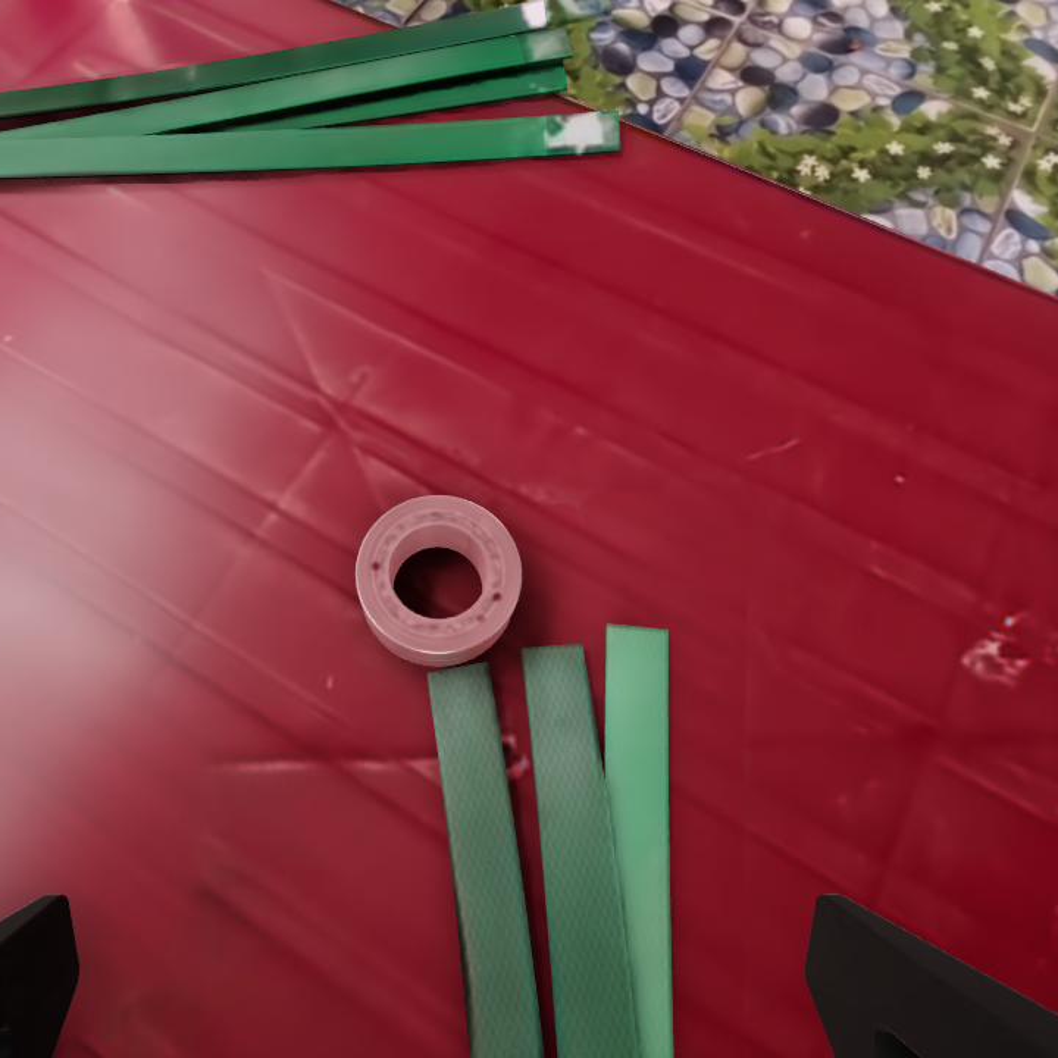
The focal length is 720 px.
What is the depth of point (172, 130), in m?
0.25
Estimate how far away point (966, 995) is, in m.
0.07
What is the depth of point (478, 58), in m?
0.26
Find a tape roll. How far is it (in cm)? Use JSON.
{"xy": [418, 531], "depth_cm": 18.4}
